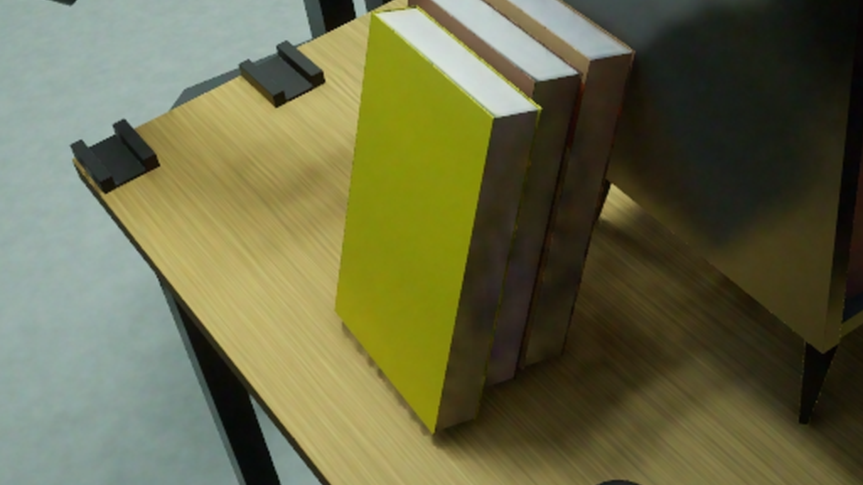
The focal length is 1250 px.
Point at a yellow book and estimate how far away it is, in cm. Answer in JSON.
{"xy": [418, 105], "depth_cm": 84.8}
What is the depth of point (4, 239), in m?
2.287
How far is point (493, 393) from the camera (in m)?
0.951
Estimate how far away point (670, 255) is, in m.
1.038
